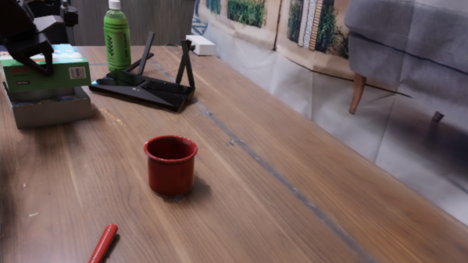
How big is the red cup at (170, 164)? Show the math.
True size ≈ 11.5 cm
Opposite edges: (170, 135), (170, 195)
Apparent size = 195 − 135 = 60 px
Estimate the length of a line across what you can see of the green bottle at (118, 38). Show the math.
True size ≈ 6.9 cm
Opposite edges: (105, 40), (129, 38)
Apparent size = √((129 − 105)² + (40 − 38)²) = 24 px
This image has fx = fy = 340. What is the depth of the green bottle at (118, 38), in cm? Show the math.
Distance from the camera = focal length × true size / apparent size = 340 × 6.9 / 24 = 97.8 cm
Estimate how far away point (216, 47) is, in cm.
144.0
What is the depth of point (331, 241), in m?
0.577
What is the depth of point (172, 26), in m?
2.584
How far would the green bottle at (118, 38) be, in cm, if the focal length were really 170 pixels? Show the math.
Distance from the camera = focal length × true size / apparent size = 170 × 6.9 / 24 = 48.9 cm
